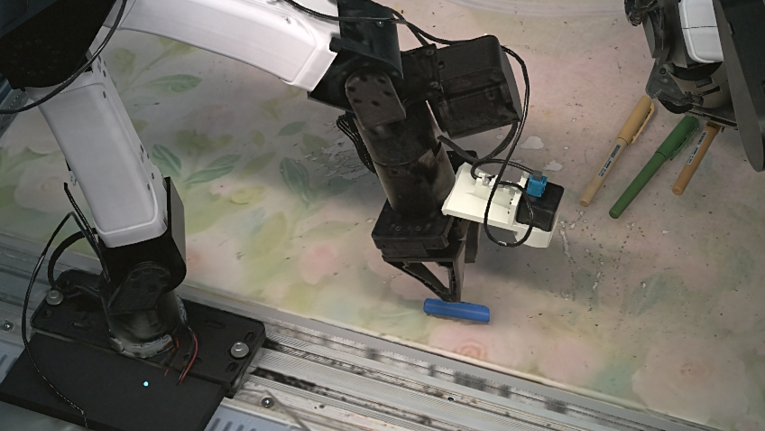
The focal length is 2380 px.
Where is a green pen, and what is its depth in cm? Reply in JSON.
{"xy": [623, 201], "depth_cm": 210.3}
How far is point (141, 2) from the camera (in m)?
1.744
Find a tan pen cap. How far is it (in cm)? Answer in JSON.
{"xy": [646, 107], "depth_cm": 217.6}
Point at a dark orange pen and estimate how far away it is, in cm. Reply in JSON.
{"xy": [691, 164], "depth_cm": 205.6}
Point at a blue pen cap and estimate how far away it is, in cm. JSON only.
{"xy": [481, 312], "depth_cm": 203.0}
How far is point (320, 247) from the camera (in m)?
2.118
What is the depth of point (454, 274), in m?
1.950
